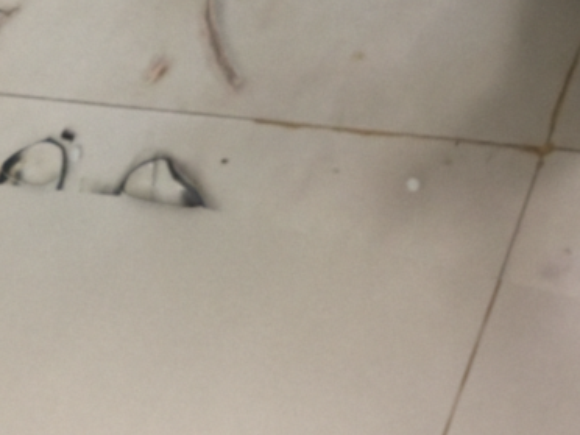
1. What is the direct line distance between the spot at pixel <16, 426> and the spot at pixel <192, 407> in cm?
15 cm
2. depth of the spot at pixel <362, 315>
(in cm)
163 cm
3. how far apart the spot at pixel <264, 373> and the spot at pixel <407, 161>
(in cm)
18 cm
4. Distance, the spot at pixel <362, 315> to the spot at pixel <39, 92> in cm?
40 cm
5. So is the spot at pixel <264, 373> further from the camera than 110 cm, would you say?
yes
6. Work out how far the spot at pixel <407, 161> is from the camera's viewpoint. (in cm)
167 cm
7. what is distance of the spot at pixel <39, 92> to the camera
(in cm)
189 cm
